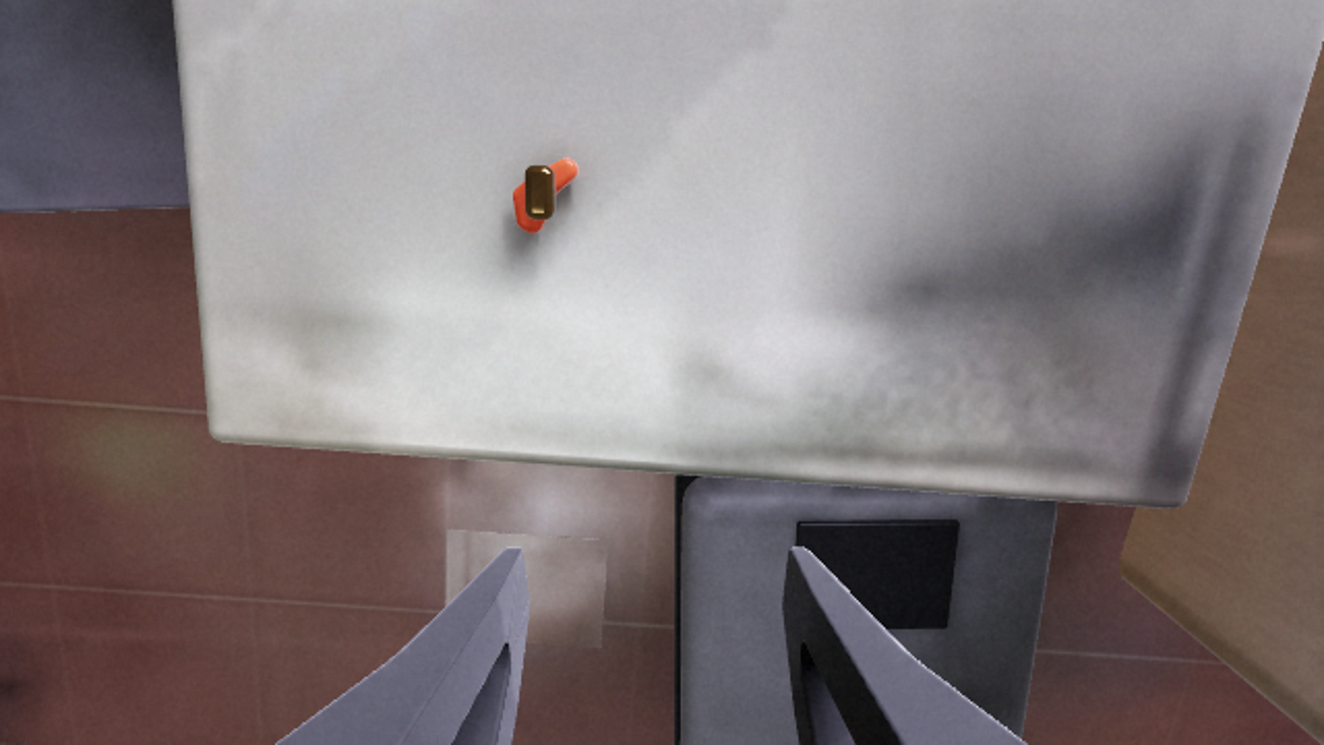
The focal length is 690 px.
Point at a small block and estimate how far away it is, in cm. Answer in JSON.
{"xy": [538, 179], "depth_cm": 17.8}
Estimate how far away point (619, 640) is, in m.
1.092
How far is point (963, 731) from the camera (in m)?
0.067
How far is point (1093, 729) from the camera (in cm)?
114.7
